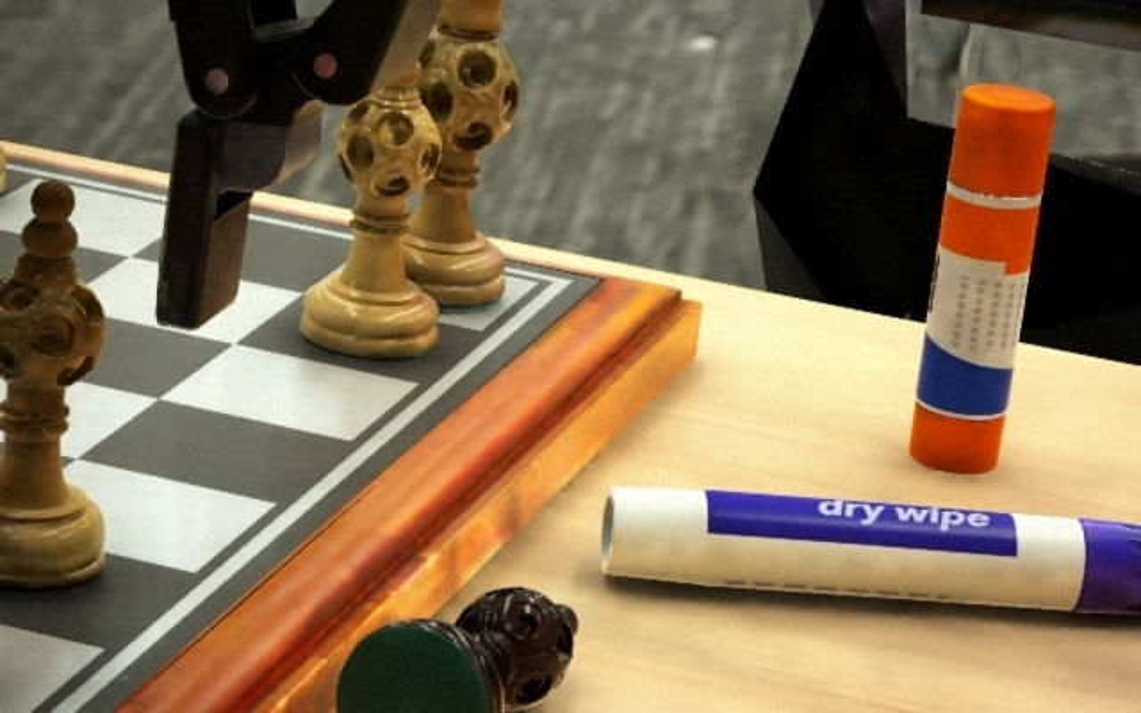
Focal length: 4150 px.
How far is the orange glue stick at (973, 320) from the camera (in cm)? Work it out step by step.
Physical size ≈ 6.1 cm
Edge pixels: (950, 472), (993, 196)
Size in pixels = √((993 - 950)² + (472 - 196)²) = 279 px
Depth = focal length × physical size / size in pixels = 4150 × 6.1 / 279 = 90.7 cm
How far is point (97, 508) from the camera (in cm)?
71.3
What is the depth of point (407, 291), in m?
0.843
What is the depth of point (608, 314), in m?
0.888
